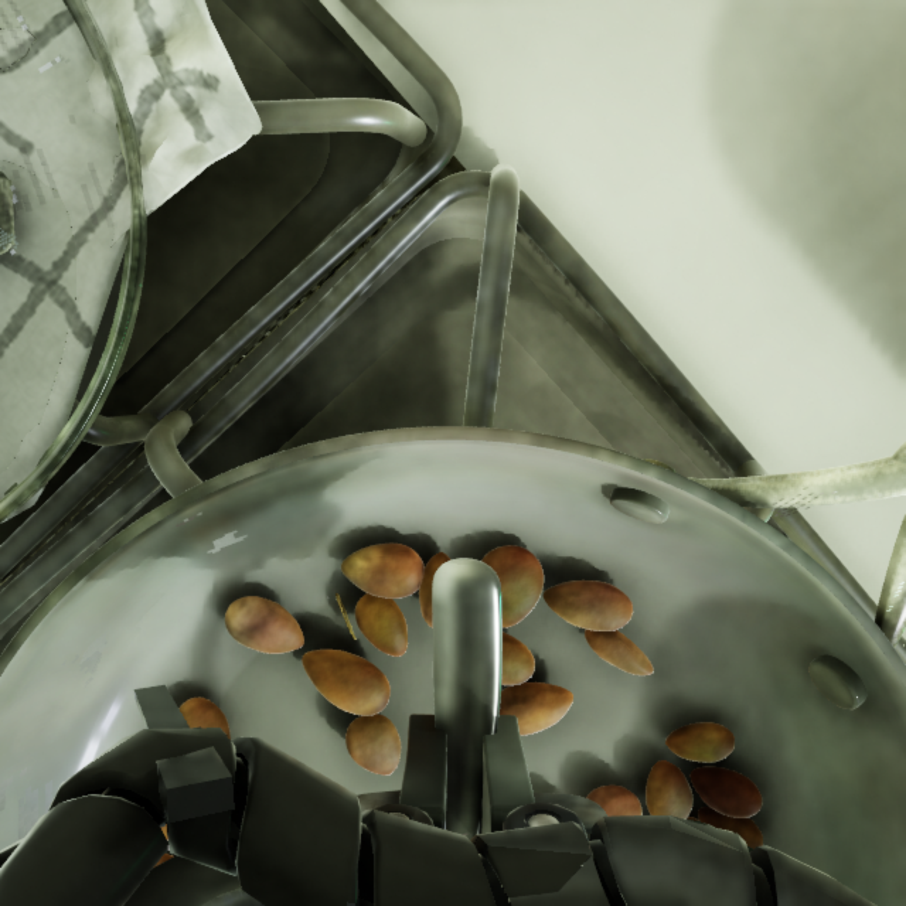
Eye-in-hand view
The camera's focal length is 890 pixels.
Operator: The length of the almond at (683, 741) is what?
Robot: 16 mm
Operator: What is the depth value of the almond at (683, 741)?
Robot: 205 mm
